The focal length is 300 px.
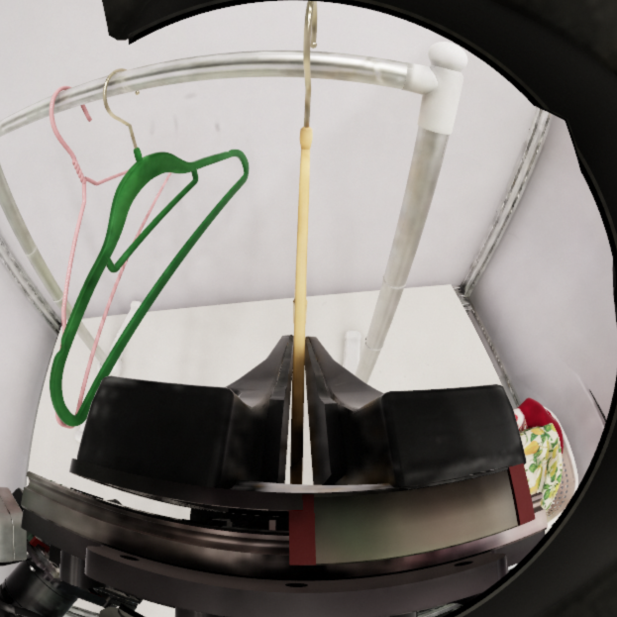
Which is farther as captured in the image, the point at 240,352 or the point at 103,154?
the point at 240,352

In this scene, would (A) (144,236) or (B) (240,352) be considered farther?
(B) (240,352)

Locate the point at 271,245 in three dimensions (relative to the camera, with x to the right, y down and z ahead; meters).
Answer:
(-0.077, -0.133, 0.625)

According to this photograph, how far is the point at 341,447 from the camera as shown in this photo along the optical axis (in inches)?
2.46

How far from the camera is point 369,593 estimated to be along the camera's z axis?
20mm

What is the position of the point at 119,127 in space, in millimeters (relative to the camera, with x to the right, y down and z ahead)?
(-309, -295, 367)

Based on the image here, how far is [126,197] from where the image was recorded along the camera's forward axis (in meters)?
0.21

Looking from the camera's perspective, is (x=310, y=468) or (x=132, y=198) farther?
(x=310, y=468)

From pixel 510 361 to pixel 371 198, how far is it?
539mm

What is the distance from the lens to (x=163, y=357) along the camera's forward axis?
60.7cm

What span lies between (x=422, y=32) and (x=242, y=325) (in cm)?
67.4

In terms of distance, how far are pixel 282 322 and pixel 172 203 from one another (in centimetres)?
43.0

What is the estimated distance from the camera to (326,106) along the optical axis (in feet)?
1.35

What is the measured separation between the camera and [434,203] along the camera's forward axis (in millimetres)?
590

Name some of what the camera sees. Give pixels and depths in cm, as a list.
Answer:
- clothes rack [418,190]: 19.6 cm
- yellow hanger [301,242]: 14.2 cm
- green hanger [131,178]: 21.0 cm
- pink hanger [75,161]: 19.8 cm

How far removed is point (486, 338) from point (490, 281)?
0.510ft

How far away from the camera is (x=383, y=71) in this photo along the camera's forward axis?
138mm

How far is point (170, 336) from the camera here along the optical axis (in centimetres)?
64.1
